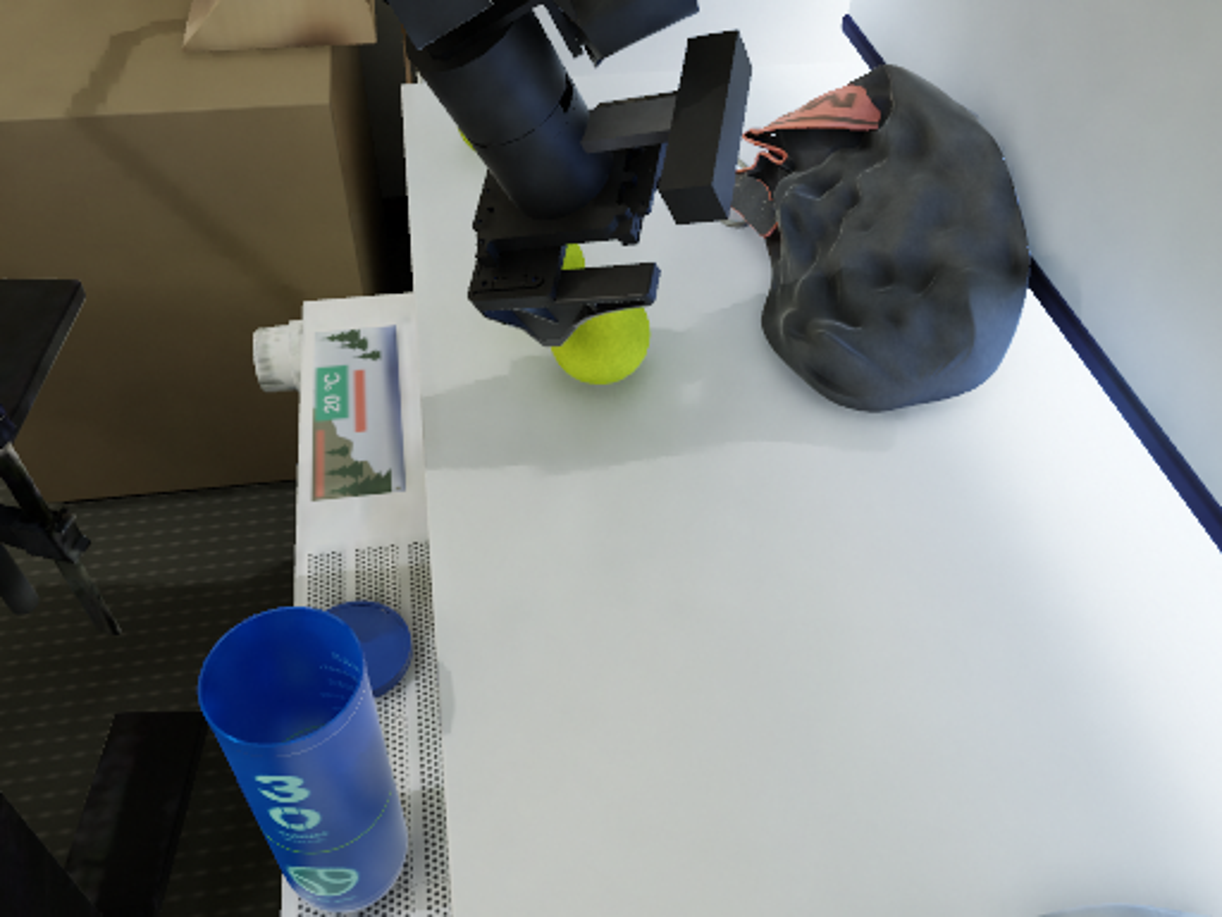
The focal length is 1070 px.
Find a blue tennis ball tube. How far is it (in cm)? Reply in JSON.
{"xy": [261, 681], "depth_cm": 55.0}
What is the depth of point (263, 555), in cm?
157.0
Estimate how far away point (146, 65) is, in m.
1.259
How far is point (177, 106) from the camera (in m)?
1.197
